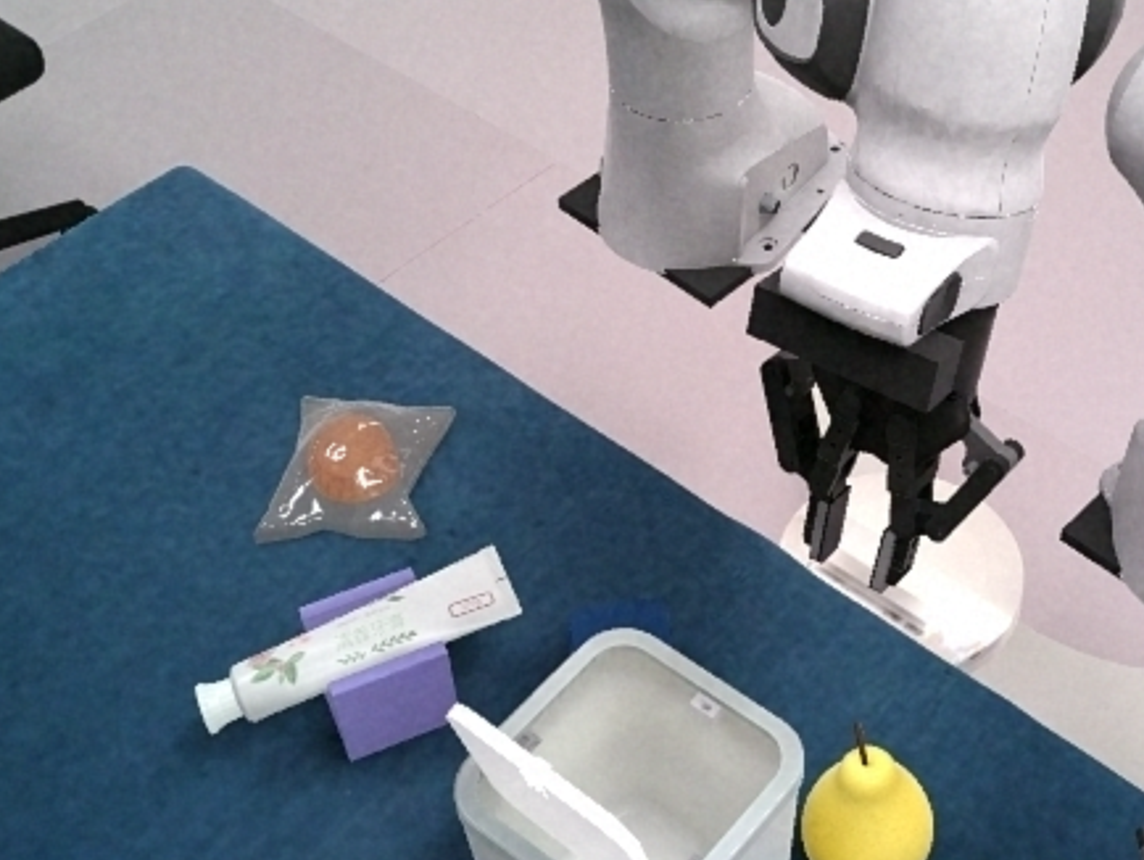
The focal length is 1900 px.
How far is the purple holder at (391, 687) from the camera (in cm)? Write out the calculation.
Physical size ≈ 7.2 cm
Edges: (338, 722), (452, 679)
Size in pixels = √((452 - 338)² + (722 - 679)²) = 122 px
Depth = focal length · physical size / size in pixels = 1900 · 7.2 / 122 = 112.1 cm
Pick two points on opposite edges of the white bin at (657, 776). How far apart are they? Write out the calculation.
Physical size ≈ 17.5 cm
Edges: (461, 766), (803, 766)
Size in pixels = 803 - 461 = 342 px
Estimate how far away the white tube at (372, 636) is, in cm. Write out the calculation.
Physical size ≈ 17.5 cm
Edges: (234, 697), (508, 578)
Size in pixels = √((508 - 234)² + (697 - 578)²) = 299 px
Depth = focal length · physical size / size in pixels = 1900 · 17.5 / 299 = 111.2 cm
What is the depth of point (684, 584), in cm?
126.3
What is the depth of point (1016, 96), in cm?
78.3
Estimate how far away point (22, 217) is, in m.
2.441
